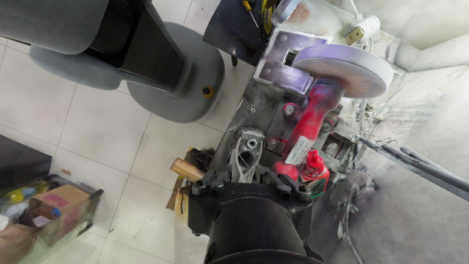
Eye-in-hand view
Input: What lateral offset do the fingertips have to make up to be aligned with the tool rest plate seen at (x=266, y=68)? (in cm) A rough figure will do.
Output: 4 cm to the right.
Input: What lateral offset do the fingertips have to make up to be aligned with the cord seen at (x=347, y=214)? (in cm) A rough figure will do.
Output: 19 cm to the right.
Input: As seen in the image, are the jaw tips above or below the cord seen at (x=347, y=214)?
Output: Above.
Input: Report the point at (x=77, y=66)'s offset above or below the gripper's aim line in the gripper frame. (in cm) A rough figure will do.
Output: 17 cm up.
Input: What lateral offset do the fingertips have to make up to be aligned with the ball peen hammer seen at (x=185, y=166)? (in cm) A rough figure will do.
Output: 12 cm to the left.
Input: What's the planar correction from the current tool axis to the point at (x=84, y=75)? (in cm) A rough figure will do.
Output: 31 cm to the left, 15 cm up.
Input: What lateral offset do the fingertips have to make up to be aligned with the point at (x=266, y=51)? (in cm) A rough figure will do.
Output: 5 cm to the right.
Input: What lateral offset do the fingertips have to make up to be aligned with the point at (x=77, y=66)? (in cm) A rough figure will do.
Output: 31 cm to the left.
